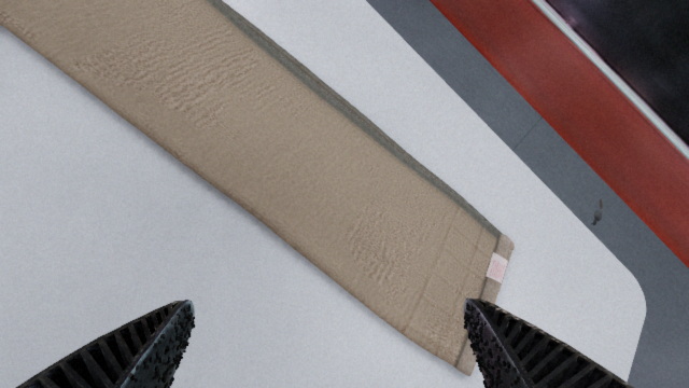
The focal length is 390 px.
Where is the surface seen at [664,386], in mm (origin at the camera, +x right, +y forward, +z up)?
(1242, 1516, -745)

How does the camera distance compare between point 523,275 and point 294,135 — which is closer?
point 294,135

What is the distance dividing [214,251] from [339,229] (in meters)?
0.107

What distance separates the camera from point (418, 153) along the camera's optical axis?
427 mm

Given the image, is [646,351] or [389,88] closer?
[389,88]

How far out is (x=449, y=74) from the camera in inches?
71.10

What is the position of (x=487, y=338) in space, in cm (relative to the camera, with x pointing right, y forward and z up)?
(4.1, 11.2, -4.1)

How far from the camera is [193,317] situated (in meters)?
0.126

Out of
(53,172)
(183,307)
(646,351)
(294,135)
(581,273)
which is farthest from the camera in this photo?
(646,351)

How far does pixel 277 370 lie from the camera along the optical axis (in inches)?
11.35

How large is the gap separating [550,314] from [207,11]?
1.534ft

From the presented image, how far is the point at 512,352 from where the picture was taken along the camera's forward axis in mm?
101

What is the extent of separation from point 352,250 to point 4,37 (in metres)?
0.328

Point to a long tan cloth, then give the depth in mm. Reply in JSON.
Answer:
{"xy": [374, 252], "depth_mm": 352}

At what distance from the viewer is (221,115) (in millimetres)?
349

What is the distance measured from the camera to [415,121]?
1.461 feet

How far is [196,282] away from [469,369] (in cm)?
24.0

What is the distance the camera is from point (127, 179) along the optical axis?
0.990 ft
